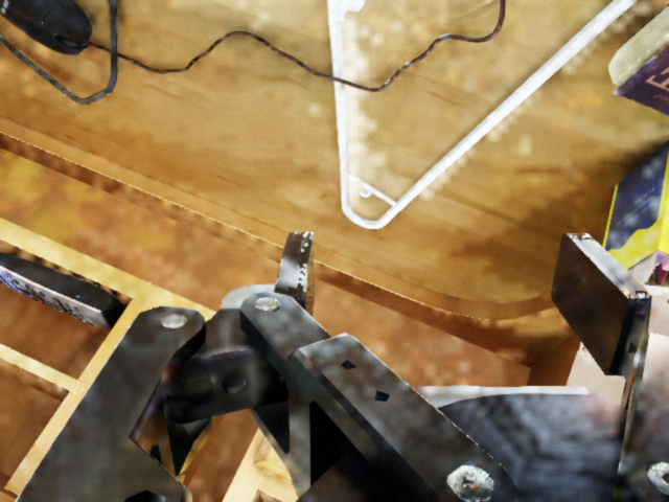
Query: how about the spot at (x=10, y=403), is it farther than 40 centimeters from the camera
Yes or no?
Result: yes
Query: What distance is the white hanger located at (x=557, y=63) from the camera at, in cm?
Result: Around 31.2 centimeters.
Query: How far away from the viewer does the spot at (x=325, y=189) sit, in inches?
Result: Looks like 20.4 inches.
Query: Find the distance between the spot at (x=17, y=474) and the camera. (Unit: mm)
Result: It's roughly 395 millimeters from the lens.
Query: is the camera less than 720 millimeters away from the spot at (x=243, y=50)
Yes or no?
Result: yes
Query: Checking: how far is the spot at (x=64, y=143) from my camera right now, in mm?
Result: Looks like 652 millimeters.
